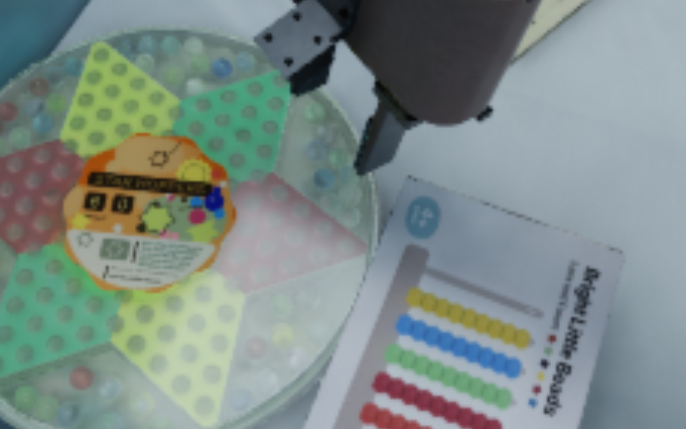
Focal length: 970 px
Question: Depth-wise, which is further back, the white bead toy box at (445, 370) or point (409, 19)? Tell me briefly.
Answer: That would be the white bead toy box at (445, 370).

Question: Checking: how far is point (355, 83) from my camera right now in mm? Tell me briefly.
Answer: I'd say 650 millimetres.

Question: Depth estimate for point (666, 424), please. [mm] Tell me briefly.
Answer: Depth: 561 millimetres.

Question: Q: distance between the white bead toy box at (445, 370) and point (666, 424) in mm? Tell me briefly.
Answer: Best guess: 139 millimetres.

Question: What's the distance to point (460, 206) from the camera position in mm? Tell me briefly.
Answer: It's 546 millimetres away.

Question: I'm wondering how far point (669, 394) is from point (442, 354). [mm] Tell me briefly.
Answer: Best guess: 144 millimetres.

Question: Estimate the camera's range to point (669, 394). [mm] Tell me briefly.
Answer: The camera is 568 millimetres from point (669, 394).

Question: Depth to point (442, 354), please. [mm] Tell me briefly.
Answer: About 512 millimetres from the camera.

